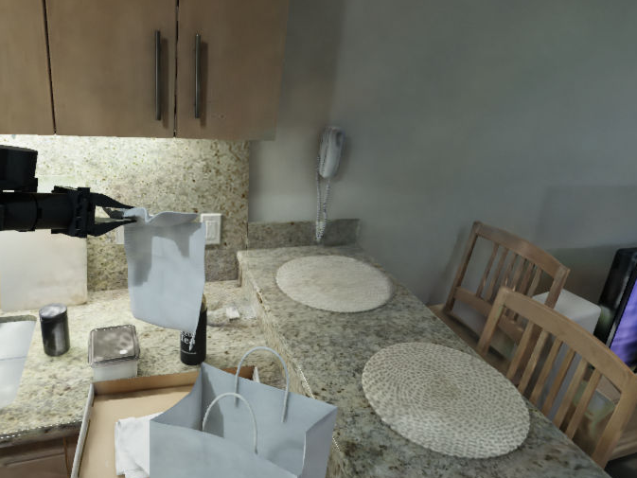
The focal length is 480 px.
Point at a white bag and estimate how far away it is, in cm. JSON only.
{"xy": [192, 460], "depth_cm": 68.1}
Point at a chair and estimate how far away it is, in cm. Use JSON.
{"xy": [600, 361], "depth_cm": 119.1}
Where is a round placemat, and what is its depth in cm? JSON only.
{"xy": [410, 380], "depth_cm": 113.9}
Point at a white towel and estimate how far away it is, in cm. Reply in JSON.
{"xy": [178, 240], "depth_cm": 84.7}
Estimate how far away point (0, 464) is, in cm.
107.8
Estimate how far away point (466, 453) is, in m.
0.946
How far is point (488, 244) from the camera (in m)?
2.187
